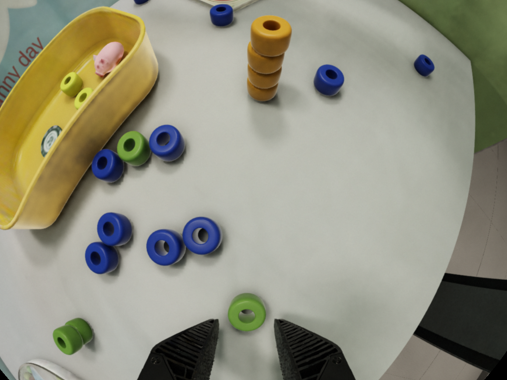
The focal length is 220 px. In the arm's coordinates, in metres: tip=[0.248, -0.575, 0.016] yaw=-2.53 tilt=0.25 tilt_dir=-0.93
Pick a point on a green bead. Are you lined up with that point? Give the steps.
Green bead: pixel (242, 300)
Going straight down, the gripper lands at: (246, 308)
Offset right in the picture ≈ -0.003 m
Offset up in the picture ≈ 0.015 m
Picture right, in the arm's axes = (cos(yaw), sin(yaw)) = (cos(-2.53), sin(-2.53)) = (-0.819, -0.574)
Picture up, in the arm's axes = (-sin(yaw), cos(yaw)) = (0.574, -0.819)
Move = offset right × picture right + offset up × picture up = -0.003 × (-0.819, -0.574) + 0.015 × (0.574, -0.819) = (0.011, -0.011) m
Target = tip + move = (0.248, -0.575) + (0.011, -0.011) = (0.259, -0.586) m
Distance to move = √(0.011² + (-0.011)²) = 0.016 m
Lined up (within 0.02 m)? 0.016 < 0.02, so yes
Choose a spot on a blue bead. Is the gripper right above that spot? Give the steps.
Blue bead: pixel (108, 224)
Going straight down, the gripper lands at: (246, 308)
Offset right in the picture ≈ -0.114 m
Offset up in the picture ≈ 0.064 m
Picture right, in the arm's axes = (cos(yaw), sin(yaw)) = (cos(-2.53), sin(-2.53)) = (-0.819, -0.574)
Picture up, in the arm's axes = (-sin(yaw), cos(yaw)) = (0.574, -0.819)
Move = offset right × picture right + offset up × picture up = -0.114 × (-0.819, -0.574) + 0.064 × (0.574, -0.819) = (0.130, 0.013) m
Target = tip + move = (0.248, -0.575) + (0.130, 0.013) = (0.378, -0.562) m
Distance to move = √(0.130² + 0.013²) = 0.131 m
Lined up (within 0.02 m)? 0.131 ≥ 0.02, so no
